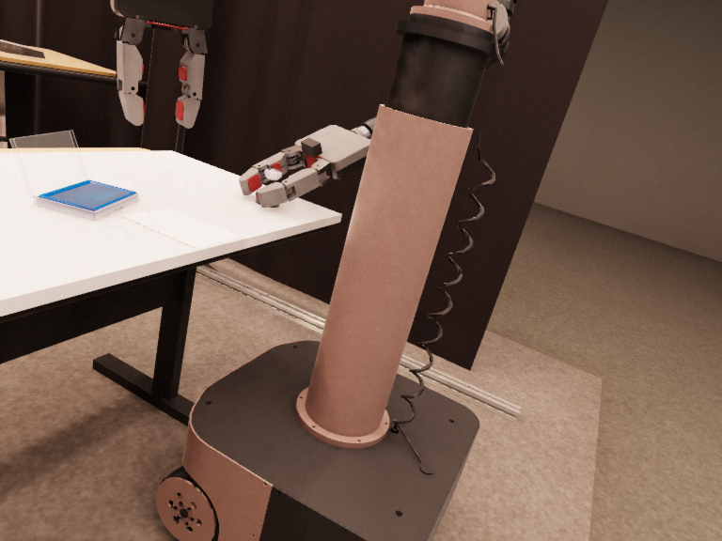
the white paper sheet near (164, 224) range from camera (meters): 0.806
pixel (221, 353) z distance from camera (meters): 1.616
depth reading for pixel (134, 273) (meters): 0.656
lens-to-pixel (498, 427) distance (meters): 1.614
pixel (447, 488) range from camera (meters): 0.932
